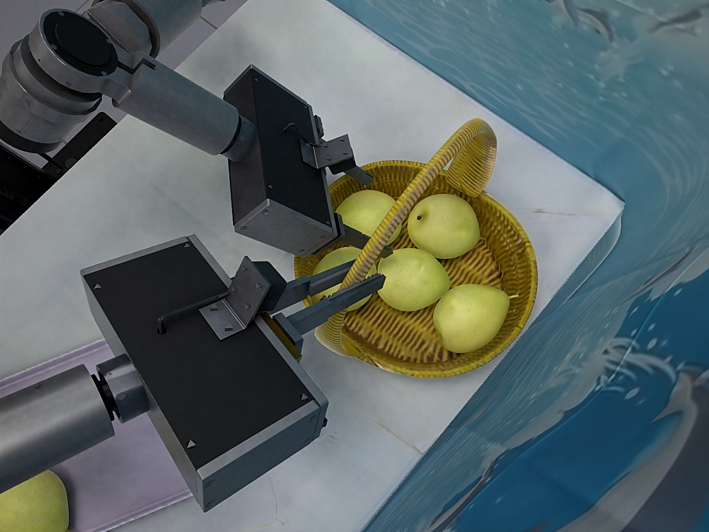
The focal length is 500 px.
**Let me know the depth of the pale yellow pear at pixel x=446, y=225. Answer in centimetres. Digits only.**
56.5

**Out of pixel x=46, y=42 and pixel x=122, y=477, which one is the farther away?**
pixel x=122, y=477

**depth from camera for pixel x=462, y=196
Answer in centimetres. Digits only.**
60.3

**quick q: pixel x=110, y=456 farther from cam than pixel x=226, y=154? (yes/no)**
yes

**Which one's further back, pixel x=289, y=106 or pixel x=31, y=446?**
pixel x=289, y=106

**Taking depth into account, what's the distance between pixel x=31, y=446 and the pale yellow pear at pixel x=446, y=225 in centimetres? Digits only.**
43.4

